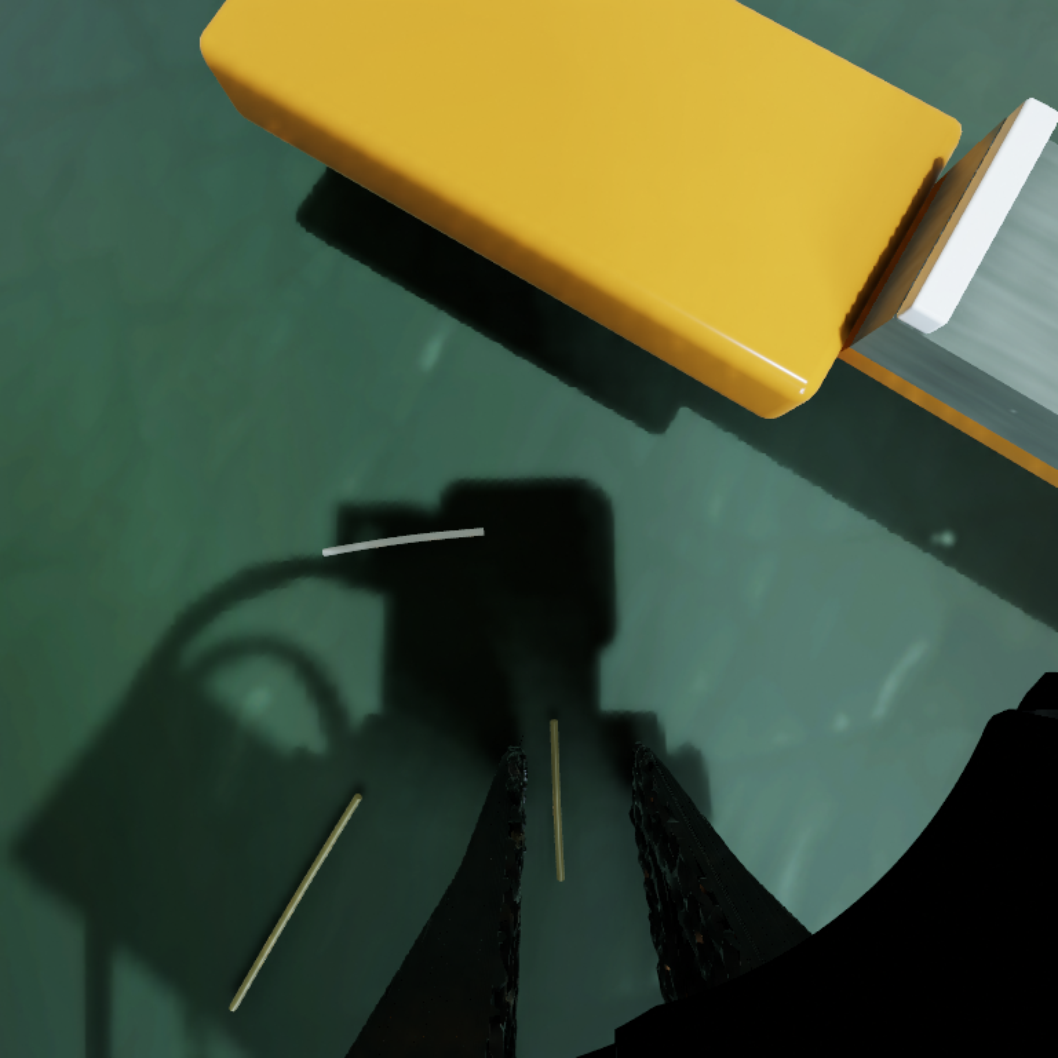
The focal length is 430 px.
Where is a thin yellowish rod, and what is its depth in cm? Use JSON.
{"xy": [555, 807], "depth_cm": 10.5}
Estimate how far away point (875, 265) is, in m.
0.066
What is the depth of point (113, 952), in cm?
10.4
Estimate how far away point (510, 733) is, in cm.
10.9
